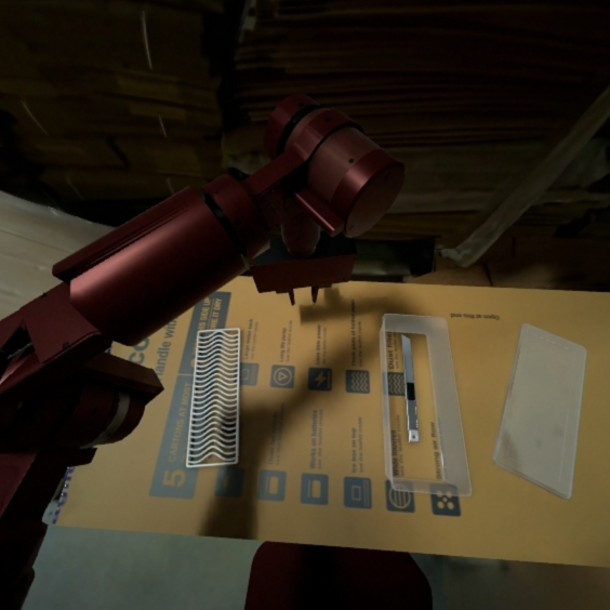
Query: how far is the silver utility knife at x=408, y=367 from the clear plastic cover at x=554, y=422 in real life
Round it.
Result: 27 cm
Query: How far is the clear plastic cover at x=554, y=422 from where the picture was taken? Round it.
Result: 48 cm
Query: Estimate the camera's range to the spot at x=406, y=553. Round it.
Result: 82 cm
